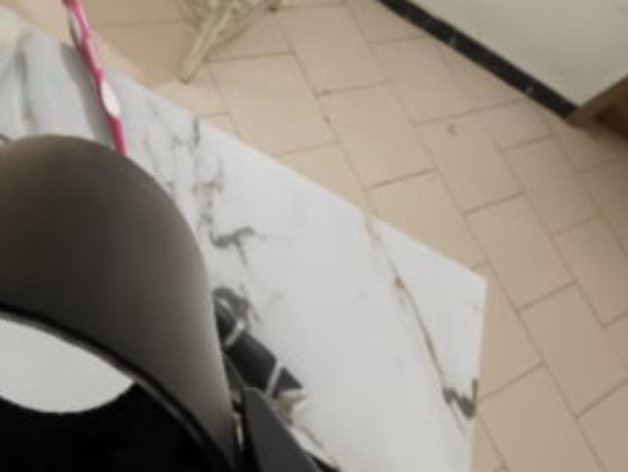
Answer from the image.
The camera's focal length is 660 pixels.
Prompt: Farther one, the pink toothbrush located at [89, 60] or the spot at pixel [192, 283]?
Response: the pink toothbrush located at [89, 60]

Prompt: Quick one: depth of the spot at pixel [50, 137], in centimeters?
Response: approx. 14.5cm

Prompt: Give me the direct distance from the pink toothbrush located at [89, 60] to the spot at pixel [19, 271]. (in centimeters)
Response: approx. 39.9cm

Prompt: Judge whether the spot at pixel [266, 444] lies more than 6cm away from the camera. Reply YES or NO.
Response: YES

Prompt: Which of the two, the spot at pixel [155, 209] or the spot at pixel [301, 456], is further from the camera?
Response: the spot at pixel [155, 209]

